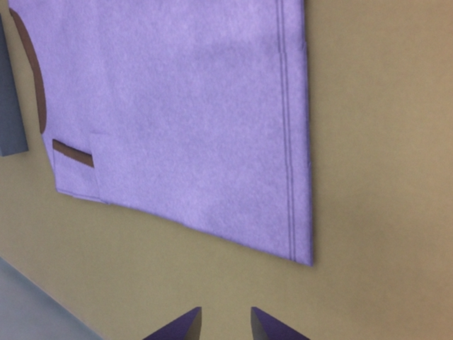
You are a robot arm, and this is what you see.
Is point (207,76) within a radius of 10 cm around the gripper fingertips? -> nope
Identify the one nearer the gripper fingertips: point (435,37) or point (96,227). -> point (435,37)
